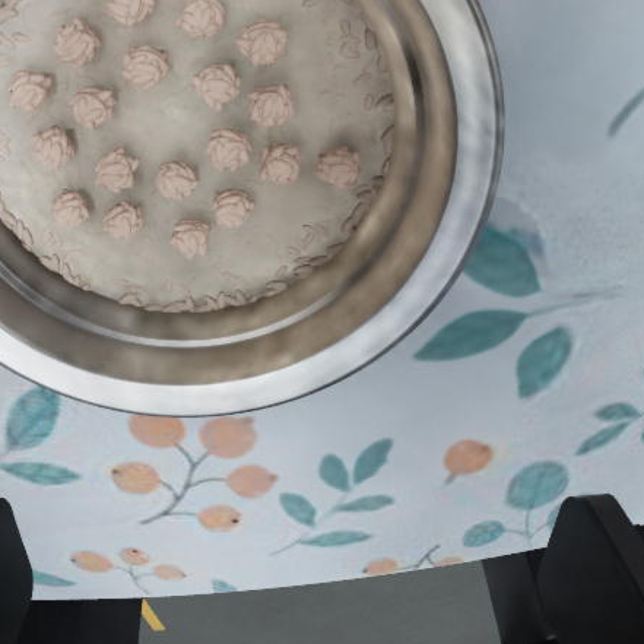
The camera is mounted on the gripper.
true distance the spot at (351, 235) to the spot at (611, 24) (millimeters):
92
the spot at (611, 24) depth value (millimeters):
134
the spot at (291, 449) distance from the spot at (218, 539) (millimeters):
70
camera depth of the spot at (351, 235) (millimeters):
149
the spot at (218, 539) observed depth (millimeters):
254
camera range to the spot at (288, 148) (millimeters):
131
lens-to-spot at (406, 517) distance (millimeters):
255
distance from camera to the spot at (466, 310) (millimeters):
188
